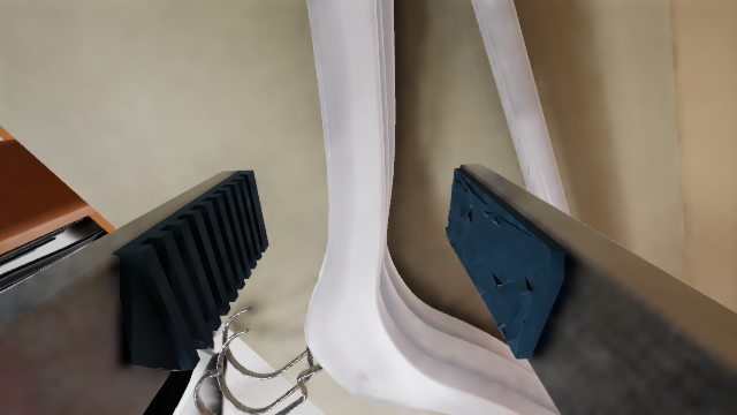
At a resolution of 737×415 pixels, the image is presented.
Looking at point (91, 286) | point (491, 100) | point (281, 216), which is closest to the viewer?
point (91, 286)

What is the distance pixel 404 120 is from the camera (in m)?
0.144

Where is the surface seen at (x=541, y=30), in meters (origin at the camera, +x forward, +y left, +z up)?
(0.128, -0.084, 0.086)

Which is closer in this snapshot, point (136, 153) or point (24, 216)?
point (136, 153)

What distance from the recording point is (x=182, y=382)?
108.9cm

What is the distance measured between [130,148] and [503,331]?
191 mm

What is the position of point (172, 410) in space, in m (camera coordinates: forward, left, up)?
(1.010, 0.751, -0.777)

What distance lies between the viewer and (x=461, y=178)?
0.068m

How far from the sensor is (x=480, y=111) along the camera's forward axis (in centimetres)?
14.3

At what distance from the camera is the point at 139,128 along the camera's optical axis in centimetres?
14.1

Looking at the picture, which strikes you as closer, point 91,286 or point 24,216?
point 91,286

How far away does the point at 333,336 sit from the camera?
13.7cm

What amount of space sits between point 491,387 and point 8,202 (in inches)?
25.74

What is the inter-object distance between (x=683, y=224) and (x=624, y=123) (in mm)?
91

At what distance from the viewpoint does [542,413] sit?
7.25 inches

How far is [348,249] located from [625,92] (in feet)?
0.548

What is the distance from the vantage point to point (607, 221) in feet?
0.565

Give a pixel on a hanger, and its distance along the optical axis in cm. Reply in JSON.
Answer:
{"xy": [366, 326], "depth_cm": 13.5}
